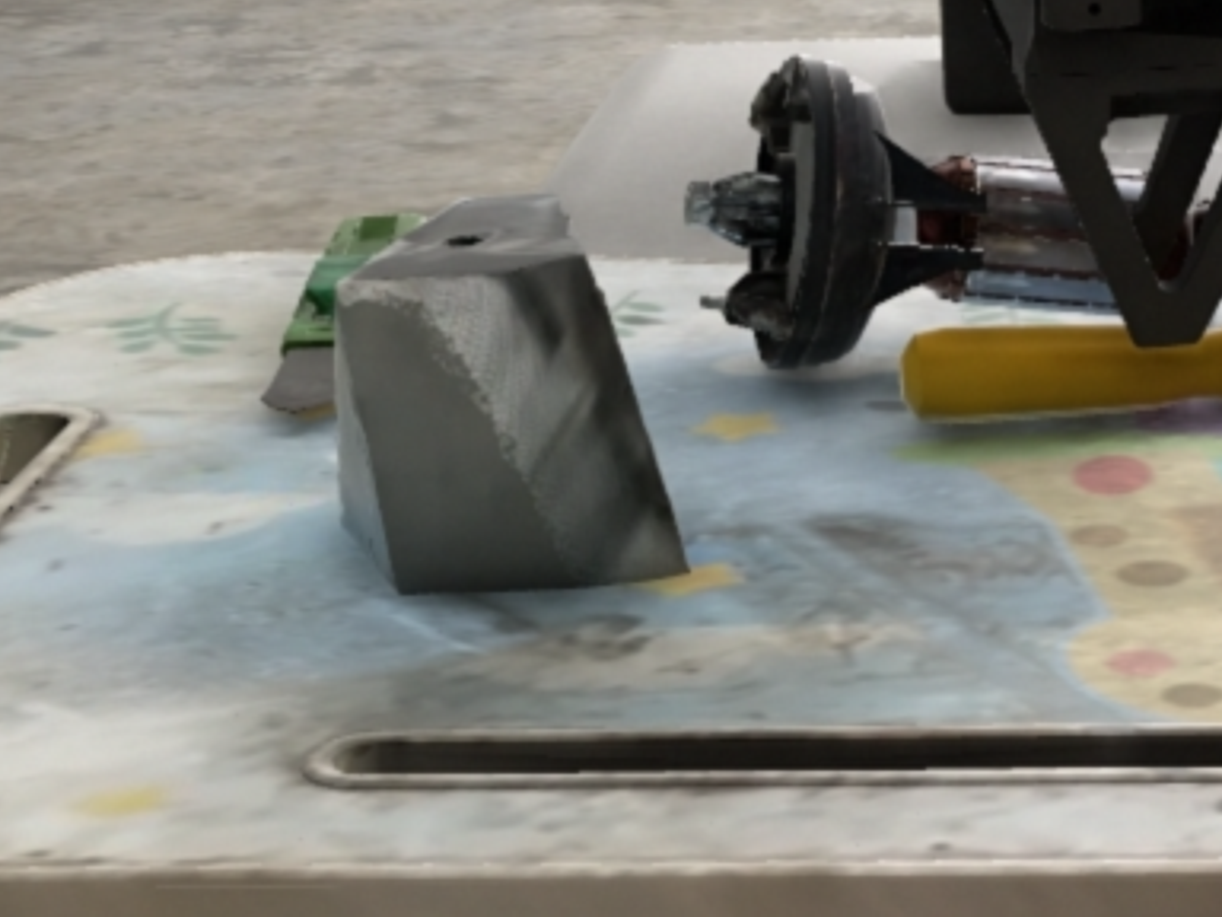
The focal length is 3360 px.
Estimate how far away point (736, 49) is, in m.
1.41
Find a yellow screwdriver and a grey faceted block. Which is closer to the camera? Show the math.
Yellow screwdriver: pixel (937, 386), depth ≈ 72.9 cm
Grey faceted block: pixel (485, 355), depth ≈ 64.7 cm
Comparison: 64.7 < 72.9
Closer to the camera: grey faceted block
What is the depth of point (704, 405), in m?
0.76
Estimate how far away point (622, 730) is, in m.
0.58
